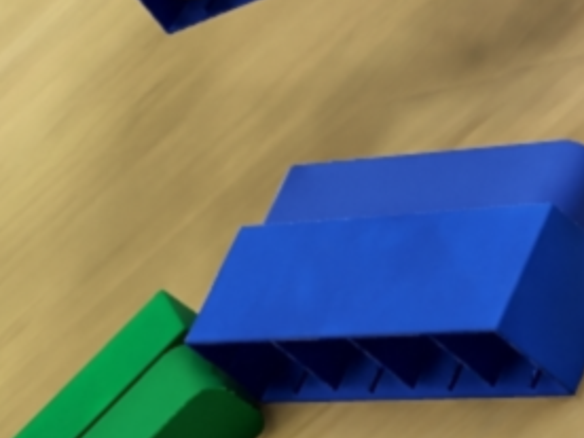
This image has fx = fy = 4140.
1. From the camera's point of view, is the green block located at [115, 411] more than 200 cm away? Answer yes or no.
No.
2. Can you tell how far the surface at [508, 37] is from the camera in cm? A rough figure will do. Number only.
115
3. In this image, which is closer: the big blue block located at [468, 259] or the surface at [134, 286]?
big blue block located at [468, 259]
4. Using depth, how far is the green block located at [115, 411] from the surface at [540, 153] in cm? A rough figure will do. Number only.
15
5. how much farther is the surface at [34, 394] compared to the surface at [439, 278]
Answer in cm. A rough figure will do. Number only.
17
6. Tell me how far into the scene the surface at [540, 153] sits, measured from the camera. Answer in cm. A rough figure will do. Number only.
105
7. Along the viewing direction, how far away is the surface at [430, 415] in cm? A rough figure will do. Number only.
107
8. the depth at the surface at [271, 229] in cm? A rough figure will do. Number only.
112
